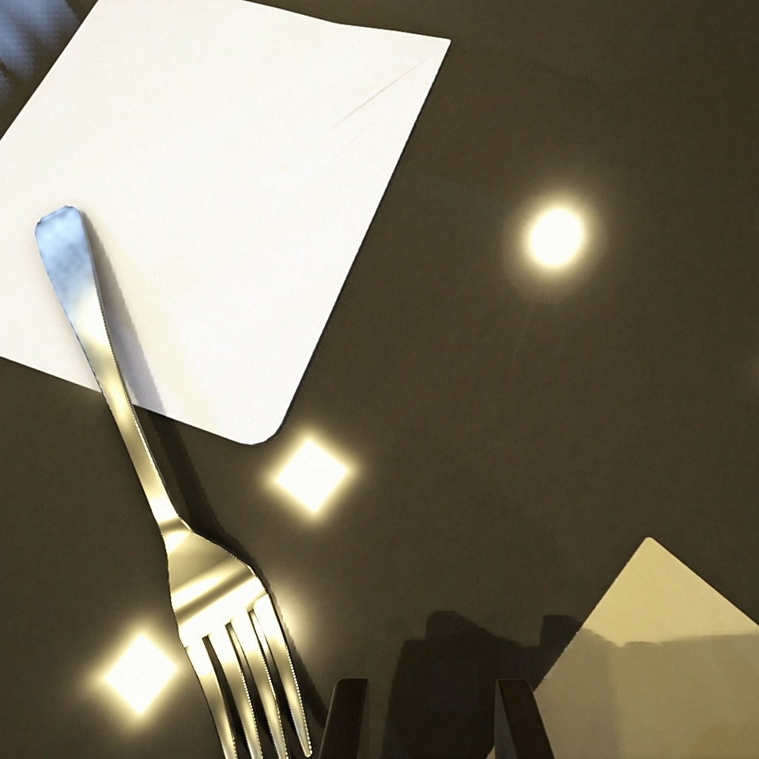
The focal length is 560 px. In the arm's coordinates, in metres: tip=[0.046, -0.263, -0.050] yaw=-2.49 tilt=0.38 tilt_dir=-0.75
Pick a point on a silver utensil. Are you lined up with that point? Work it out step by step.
Silver utensil: pixel (192, 564)
Going straight down, the gripper lands at: (436, 675)
Offset right in the picture ≈ -0.070 m
Offset up in the picture ≈ 0.030 m
Picture right, in the arm's axes = (cos(yaw), sin(yaw)) = (cos(-2.49), sin(-2.49)) = (-0.795, -0.606)
Picture up, in the arm's axes = (-sin(yaw), cos(yaw)) = (0.606, -0.795)
Move = offset right · picture right + offset up · picture up = -0.070 · (-0.795, -0.606) + 0.030 · (0.606, -0.795) = (0.074, 0.019) m
New position = tip + move = (0.046, -0.263) + (0.074, 0.019) = (0.120, -0.244) m
Distance to move = √(0.074² + 0.019²) = 0.076 m
Lined up (within 0.02 m)? 0.076 ≥ 0.02, so no
